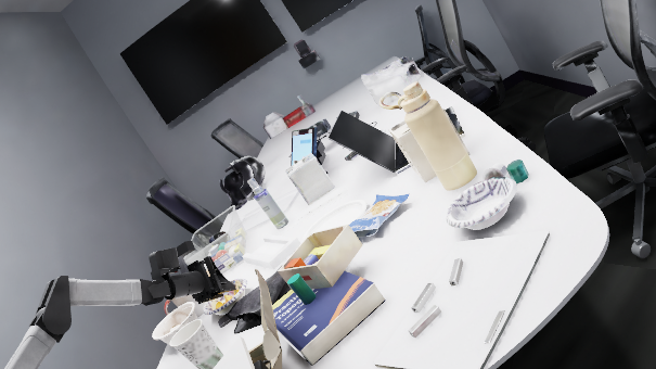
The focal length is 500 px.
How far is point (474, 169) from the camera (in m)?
1.154
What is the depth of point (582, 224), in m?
0.753
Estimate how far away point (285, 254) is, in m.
1.404
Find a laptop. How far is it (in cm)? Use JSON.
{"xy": [364, 140], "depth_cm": 160.0}
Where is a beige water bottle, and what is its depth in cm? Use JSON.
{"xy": [432, 118], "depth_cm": 109.7}
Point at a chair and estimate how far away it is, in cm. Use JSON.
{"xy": [591, 132], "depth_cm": 166.9}
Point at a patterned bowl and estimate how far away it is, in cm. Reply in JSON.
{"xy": [483, 195], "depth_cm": 100.7}
